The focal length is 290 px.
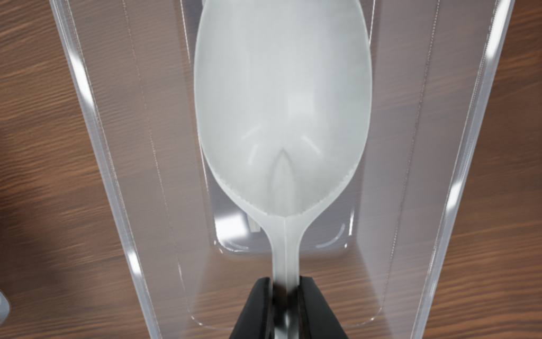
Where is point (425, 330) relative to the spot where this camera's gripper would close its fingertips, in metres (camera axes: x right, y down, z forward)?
(0.144, 0.114, 0.189)

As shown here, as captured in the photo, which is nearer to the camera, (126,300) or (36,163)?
(36,163)

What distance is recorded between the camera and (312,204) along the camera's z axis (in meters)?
0.07

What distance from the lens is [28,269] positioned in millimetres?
253

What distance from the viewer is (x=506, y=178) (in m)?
0.22

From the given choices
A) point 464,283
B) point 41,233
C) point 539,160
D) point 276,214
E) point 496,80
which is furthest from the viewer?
point 464,283

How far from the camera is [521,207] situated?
22.7cm

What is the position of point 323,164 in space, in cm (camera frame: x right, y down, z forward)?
(1.3, -0.1, 7.2)

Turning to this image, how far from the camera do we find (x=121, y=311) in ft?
0.90

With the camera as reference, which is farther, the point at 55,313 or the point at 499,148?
the point at 55,313

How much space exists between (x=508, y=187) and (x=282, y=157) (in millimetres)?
228

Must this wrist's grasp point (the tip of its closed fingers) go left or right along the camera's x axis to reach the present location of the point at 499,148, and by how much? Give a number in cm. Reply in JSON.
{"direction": "right", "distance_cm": 15.6}

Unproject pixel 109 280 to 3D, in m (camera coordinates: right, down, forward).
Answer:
(-0.142, 0.098, 0.258)

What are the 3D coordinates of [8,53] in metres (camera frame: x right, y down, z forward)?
(-0.163, -0.072, 0.182)

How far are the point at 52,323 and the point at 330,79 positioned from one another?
353mm

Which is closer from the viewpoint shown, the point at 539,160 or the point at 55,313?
the point at 539,160

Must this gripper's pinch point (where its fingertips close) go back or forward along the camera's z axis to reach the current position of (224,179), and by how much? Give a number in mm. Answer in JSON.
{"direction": "back", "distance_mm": 24}

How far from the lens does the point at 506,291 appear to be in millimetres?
262

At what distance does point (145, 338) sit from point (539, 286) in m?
0.37

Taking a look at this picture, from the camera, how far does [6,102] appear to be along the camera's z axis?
195 millimetres

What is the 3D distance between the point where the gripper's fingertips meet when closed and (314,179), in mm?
44

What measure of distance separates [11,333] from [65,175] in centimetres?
20.0

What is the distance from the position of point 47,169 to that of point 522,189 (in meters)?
0.35

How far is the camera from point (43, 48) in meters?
0.18

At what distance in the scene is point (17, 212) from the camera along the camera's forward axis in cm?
23.0

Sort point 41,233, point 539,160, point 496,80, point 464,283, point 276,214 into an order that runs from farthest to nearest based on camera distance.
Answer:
point 464,283 > point 41,233 > point 539,160 > point 496,80 > point 276,214

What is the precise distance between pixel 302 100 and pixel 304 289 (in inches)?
2.05
